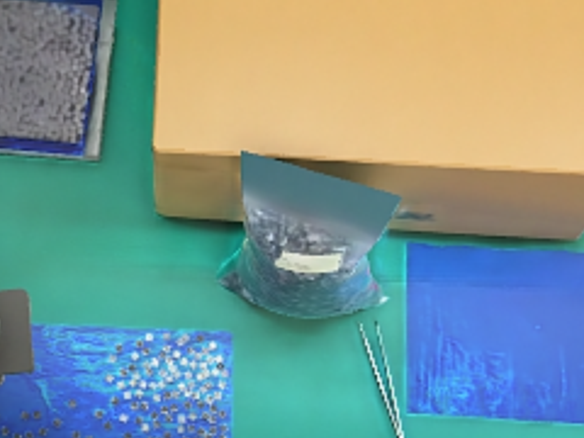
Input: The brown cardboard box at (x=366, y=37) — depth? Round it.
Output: around 104 cm
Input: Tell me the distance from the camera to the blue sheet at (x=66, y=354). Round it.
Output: around 108 cm
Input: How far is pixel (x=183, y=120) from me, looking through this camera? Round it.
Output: around 100 cm
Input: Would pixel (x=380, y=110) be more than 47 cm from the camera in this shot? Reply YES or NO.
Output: YES
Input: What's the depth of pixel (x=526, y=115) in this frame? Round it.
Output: around 102 cm
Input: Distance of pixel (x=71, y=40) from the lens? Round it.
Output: around 117 cm
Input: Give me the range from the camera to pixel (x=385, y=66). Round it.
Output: around 103 cm
